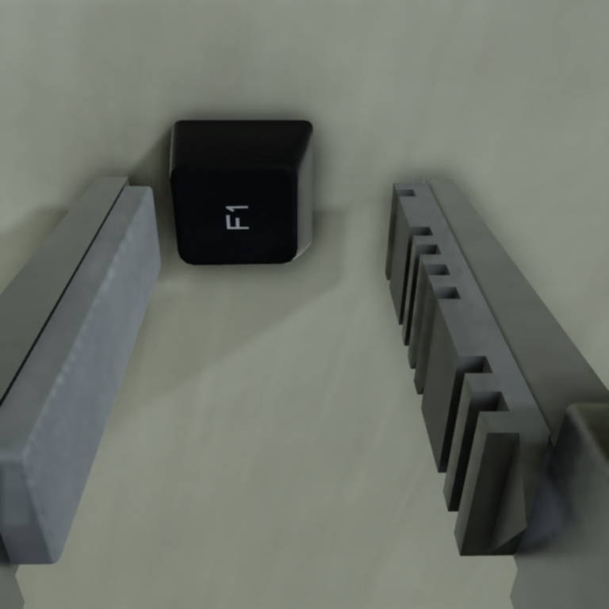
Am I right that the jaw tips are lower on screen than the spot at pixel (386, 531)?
no

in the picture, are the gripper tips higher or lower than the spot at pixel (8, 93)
lower

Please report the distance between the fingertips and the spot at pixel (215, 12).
2.6 centimetres

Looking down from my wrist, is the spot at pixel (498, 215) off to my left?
no

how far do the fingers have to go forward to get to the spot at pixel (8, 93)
1.1 centimetres

